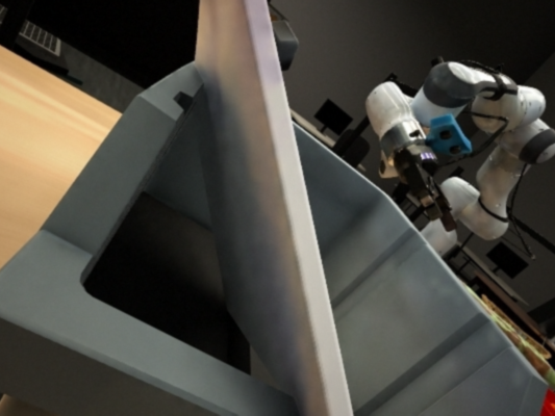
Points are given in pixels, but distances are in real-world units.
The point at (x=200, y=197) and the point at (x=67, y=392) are 13.2 inches apart.
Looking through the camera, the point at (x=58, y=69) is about 48.7 inches away.
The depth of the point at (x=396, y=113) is 30.4 inches.
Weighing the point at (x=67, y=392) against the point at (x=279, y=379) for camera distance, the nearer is the point at (x=67, y=392).
